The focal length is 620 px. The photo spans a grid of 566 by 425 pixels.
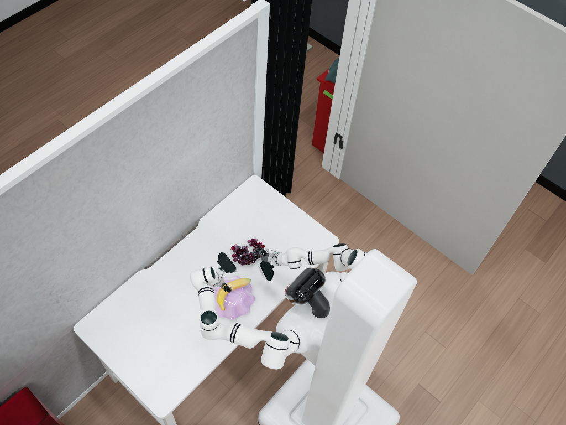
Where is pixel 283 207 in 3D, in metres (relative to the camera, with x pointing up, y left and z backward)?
(0.024, -0.004, -3.185)

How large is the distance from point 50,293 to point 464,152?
2.123 meters

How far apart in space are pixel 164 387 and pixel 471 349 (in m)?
1.860

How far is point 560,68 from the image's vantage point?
8.322ft

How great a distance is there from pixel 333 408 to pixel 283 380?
1.011 meters

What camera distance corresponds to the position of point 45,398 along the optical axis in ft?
9.887

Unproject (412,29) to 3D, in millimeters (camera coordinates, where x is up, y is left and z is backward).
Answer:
(874, -618, -2948)

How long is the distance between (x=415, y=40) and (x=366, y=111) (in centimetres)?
66.0

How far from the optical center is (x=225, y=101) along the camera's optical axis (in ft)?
8.633

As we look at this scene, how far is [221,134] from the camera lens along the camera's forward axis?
2.791 meters

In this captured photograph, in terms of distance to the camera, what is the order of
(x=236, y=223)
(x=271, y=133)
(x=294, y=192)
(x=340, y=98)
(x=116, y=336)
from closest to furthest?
1. (x=116, y=336)
2. (x=236, y=223)
3. (x=271, y=133)
4. (x=340, y=98)
5. (x=294, y=192)

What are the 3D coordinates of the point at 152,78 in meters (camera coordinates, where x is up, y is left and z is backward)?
(0.472, 0.461, -2.176)

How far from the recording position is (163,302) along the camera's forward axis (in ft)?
9.412

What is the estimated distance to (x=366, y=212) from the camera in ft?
13.384

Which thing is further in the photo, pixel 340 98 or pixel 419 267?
pixel 419 267

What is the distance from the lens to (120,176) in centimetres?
238.0

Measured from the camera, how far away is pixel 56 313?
2634 millimetres

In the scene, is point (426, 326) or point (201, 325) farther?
point (426, 326)

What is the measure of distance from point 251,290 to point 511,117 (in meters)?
1.456

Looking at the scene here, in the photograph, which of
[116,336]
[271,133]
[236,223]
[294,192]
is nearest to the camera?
[116,336]

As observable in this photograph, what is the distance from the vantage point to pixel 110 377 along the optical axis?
336.2 cm

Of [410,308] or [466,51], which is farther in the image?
[410,308]

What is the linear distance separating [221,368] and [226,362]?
0.042 meters
